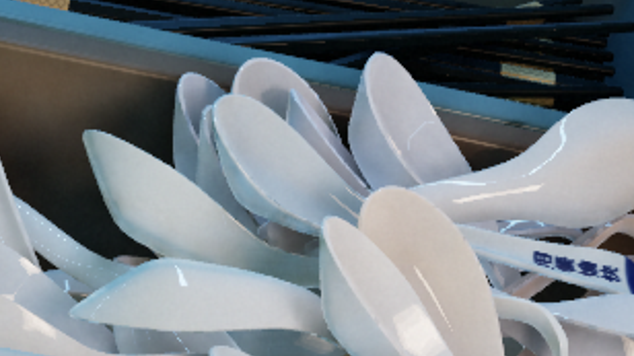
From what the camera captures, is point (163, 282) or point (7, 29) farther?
point (7, 29)

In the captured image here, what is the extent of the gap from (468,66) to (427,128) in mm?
190

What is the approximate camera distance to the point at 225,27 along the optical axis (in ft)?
5.001

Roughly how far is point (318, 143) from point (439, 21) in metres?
0.227

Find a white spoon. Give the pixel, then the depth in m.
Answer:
[616,178], 1.355 m

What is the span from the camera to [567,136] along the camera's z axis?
135.1cm

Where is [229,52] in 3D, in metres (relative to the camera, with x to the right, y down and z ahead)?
(-0.028, -0.041, 1.392)

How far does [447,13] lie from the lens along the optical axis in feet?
5.087

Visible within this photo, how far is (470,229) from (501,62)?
0.247 meters

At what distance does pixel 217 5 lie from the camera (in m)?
1.550

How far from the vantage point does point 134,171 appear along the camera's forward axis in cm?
129.9

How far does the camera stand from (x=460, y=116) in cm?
139.3

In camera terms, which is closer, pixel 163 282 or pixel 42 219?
pixel 163 282

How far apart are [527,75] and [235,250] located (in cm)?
28.9

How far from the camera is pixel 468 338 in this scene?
1.301 m

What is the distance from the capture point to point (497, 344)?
4.251 feet

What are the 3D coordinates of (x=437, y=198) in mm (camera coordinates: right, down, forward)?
(38, 6, 1335)

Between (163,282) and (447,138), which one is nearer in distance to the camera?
(163,282)
